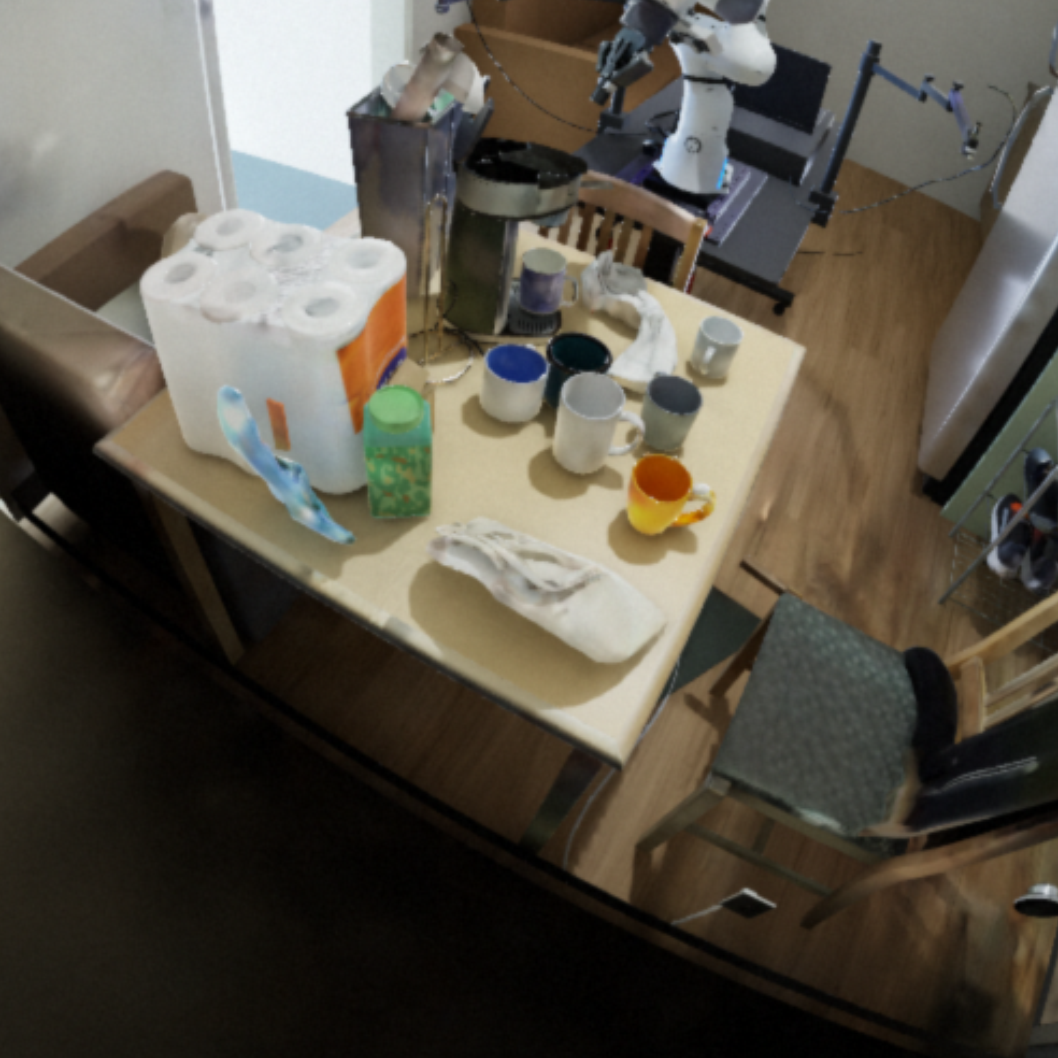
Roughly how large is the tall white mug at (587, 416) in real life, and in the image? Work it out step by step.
Physical size ~ 13.2 cm
Endpoints: (568, 378), (608, 457)
Apparent size = sqrt((608 - 568)**2 + (457 - 378)**2) = 89 px
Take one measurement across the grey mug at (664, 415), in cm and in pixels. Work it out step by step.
Physical size ~ 11.6 cm
Endpoints: (650, 444), (683, 378)
Apparent size = sqrt((683 - 650)**2 + (444 - 378)**2) = 74 px
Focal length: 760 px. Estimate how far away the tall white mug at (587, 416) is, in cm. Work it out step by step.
Distance = focal length * physical size / apparent size = 760 * 13.2 / 89 = 112.7 cm
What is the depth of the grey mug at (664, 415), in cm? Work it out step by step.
Distance = focal length * physical size / apparent size = 760 * 11.6 / 74 = 119.1 cm
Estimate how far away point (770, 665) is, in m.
1.25
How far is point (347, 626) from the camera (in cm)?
178.6
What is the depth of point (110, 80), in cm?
151.3
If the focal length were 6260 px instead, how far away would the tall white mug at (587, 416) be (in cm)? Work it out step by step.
Distance = focal length * physical size / apparent size = 6260 * 13.2 / 89 = 928.4 cm
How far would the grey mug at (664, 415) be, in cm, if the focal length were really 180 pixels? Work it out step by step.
Distance = focal length * physical size / apparent size = 180 * 11.6 / 74 = 28.2 cm
